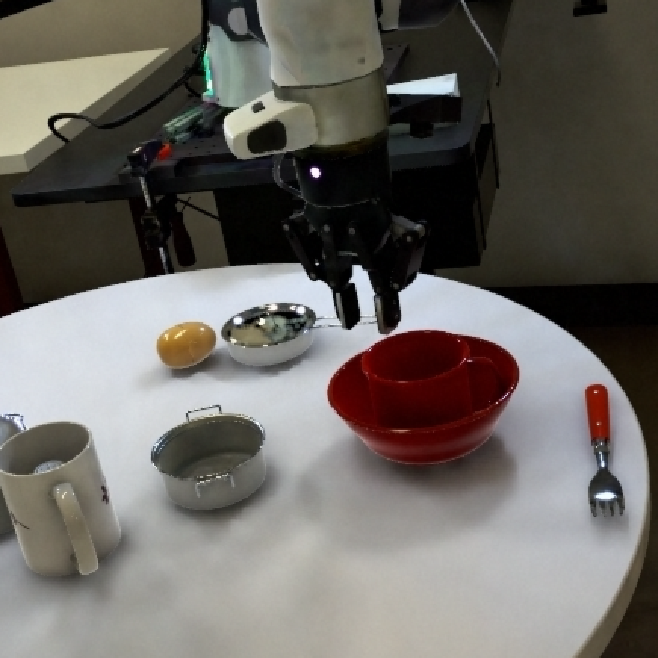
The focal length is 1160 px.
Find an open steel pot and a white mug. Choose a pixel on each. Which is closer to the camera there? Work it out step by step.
Open steel pot: at (235, 459), depth ≈ 103.9 cm
White mug: at (76, 536), depth ≈ 87.5 cm
Depths: 87.5 < 103.9
Answer: white mug
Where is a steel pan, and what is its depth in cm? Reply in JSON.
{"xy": [292, 348], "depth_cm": 118.2}
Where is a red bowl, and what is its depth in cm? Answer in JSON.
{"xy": [434, 446], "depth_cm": 93.8}
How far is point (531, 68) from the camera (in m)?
2.44
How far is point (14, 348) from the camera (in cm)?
134.7
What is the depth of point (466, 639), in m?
0.78
